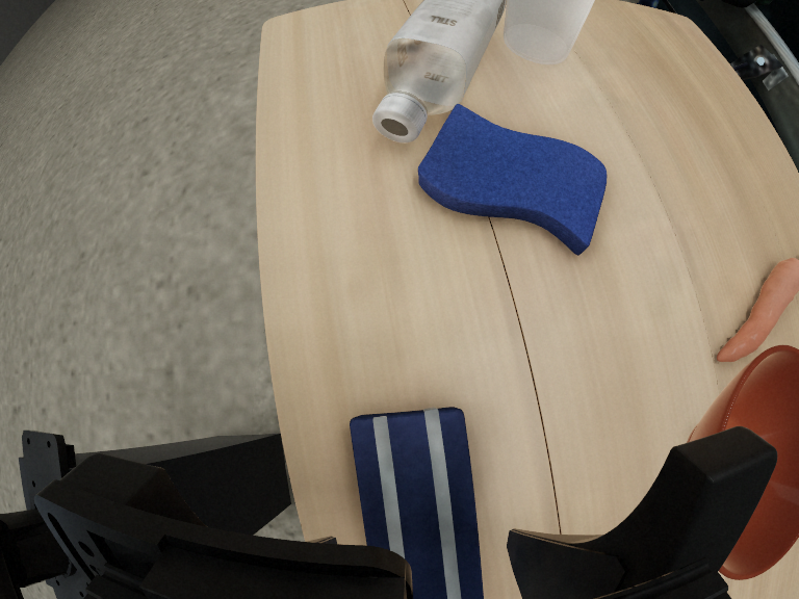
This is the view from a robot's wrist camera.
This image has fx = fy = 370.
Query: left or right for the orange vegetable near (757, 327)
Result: Right!
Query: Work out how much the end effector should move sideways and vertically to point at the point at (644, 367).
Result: 14.8 centimetres right and 4.3 centimetres up.
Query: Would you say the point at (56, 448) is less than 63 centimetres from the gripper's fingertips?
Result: yep
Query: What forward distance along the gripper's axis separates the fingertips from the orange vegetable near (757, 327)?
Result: 7.7 centimetres along the approach axis.
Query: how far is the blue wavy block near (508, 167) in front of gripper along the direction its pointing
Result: Looks like 12.7 centimetres.
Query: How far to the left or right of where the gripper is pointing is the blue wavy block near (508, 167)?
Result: 5.6 centimetres right, more or less.
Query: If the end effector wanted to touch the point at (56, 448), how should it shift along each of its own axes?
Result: The gripper should go 29.4 centimetres left, 3.2 centimetres down and 4.6 centimetres forward.
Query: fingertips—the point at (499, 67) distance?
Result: About 34.4 centimetres.
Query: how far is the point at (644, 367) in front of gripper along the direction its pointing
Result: 8.5 centimetres from the fingertips.
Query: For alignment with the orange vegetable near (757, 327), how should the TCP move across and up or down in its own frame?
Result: It's 25.9 centimetres right and 6.9 centimetres up.
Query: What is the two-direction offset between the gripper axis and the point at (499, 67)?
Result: Go 7.1 centimetres right and 27.1 centimetres up.
